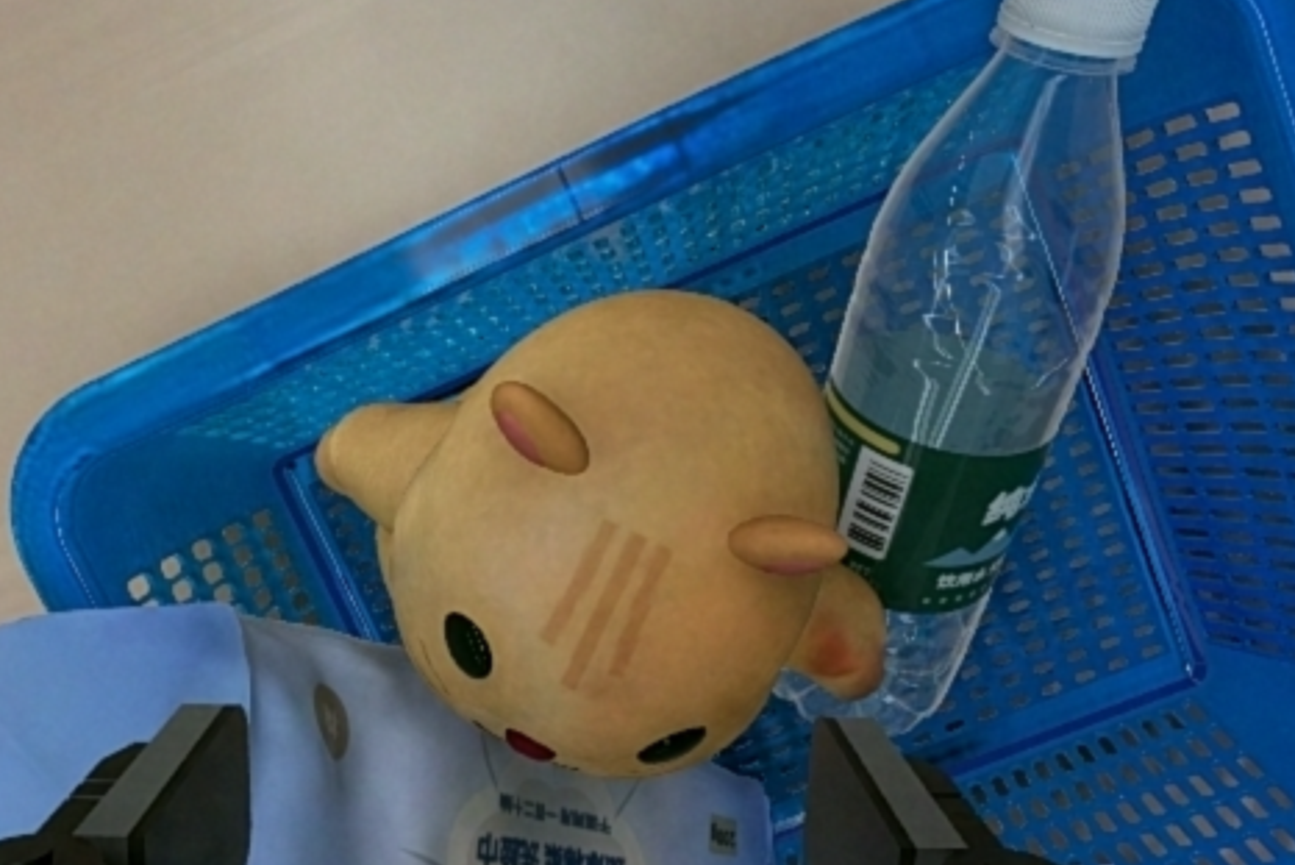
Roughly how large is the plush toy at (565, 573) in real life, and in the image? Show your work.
Actual size ≈ 9.7 cm
Opposite edges: (406, 647), (835, 449)
Size in the image = √((835 − 406)² + (647 − 449)²) = 472 px
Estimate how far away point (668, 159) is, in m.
0.294
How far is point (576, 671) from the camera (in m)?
0.221
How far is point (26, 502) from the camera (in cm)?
31.9
